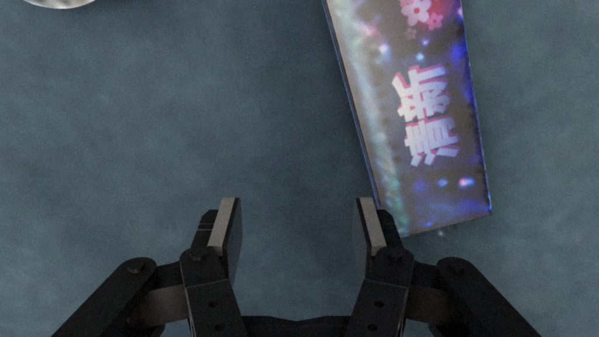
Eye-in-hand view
**Question:** Which is the far one, the spot at x=147, y=179 or the spot at x=239, y=28?
A) the spot at x=147, y=179
B) the spot at x=239, y=28
**Answer:** A

**Question:** How far is the spot at x=147, y=179 located from the spot at x=357, y=111?
A) 6.8cm
B) 12.4cm
C) 22.8cm
D) 3.7cm
**Answer:** B

**Question:** Which is closer to the camera if you compare the spot at x=357, y=111 and the spot at x=106, y=195?
A) the spot at x=106, y=195
B) the spot at x=357, y=111
**Answer:** B

**Question:** Which is the more distant of the spot at x=349, y=28 and the spot at x=120, y=171?
A) the spot at x=349, y=28
B) the spot at x=120, y=171
**Answer:** B

